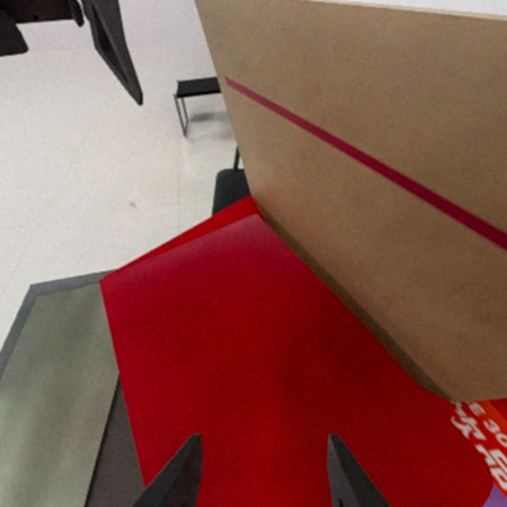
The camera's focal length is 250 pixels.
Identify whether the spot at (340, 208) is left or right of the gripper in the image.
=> right
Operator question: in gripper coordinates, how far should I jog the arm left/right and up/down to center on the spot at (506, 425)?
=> right by 120 millimeters, down by 28 millimeters
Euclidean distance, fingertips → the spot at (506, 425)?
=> ~129 millimeters
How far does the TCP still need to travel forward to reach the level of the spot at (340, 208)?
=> ~57 millimeters
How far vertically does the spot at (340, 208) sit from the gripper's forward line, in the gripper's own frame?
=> up by 80 millimeters
